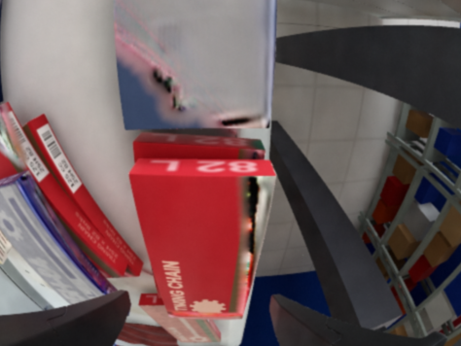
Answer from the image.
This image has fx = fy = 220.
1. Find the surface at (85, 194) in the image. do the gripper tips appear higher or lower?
Lower
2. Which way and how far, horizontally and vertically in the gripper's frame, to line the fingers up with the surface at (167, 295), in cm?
2.3 centimetres left, then 2.4 centimetres down
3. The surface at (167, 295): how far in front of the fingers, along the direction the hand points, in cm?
About 3.2 centimetres
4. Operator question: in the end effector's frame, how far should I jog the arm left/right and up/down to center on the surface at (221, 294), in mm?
12 millimetres right, then 19 millimetres down
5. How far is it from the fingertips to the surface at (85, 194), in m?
About 0.094 metres
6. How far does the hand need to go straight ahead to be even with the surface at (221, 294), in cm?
About 3.0 centimetres
